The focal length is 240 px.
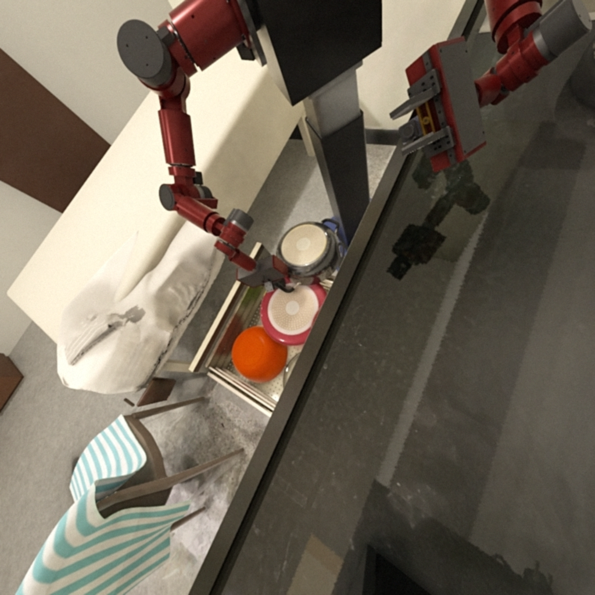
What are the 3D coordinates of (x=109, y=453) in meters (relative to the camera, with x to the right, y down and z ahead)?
(-0.831, 0.690, 1.063)

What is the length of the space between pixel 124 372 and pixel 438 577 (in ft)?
3.869

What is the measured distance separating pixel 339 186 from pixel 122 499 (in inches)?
54.59

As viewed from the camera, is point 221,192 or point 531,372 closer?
point 531,372

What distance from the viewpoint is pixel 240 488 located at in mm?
451

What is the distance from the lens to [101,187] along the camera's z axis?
54.26 inches

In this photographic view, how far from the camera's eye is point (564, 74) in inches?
20.76

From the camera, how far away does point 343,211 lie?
116.3cm

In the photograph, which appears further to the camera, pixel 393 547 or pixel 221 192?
pixel 221 192

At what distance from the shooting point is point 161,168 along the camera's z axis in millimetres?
1241

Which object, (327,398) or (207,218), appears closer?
(327,398)

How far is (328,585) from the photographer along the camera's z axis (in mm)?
379

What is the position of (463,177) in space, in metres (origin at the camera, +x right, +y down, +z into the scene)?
(0.363, -0.262, 0.525)

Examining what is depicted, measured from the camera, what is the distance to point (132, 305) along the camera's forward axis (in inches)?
40.32

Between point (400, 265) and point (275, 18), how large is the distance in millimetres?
612

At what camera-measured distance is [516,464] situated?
0.355m

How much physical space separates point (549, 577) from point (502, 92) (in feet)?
2.396
